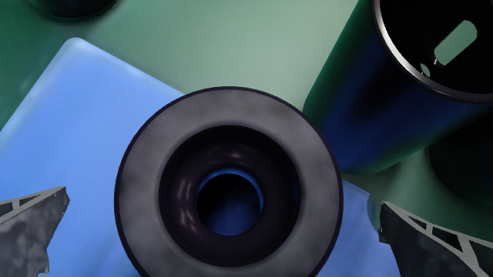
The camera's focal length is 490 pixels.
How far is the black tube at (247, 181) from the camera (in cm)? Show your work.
Actual size ≈ 5.0 cm
Edge pixels: (115, 181), (341, 181)
Apparent size = 341 - 115 = 226 px
Distance from the camera = focal length × actual size / apparent size = 490 × 5.0 / 226 = 10.8 cm
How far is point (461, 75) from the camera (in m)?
0.179
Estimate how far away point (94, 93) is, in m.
0.229
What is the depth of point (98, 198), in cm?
21.8
